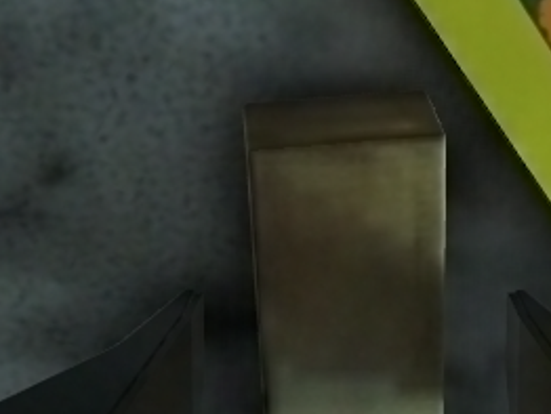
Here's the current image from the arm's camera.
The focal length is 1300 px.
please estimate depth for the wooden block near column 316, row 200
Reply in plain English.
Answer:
16.2 cm, roughly.
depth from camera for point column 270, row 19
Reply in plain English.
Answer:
Roughly 16.6 cm.
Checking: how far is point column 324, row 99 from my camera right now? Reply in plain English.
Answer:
It's about 16.9 cm away.
